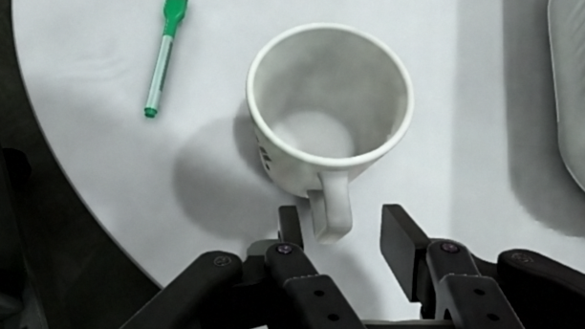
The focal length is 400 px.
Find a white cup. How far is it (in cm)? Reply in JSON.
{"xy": [339, 121], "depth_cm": 31.1}
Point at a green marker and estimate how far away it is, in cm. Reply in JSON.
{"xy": [158, 90], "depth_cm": 32.1}
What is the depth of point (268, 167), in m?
0.28
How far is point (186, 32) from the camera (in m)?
0.36
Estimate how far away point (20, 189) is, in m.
1.08
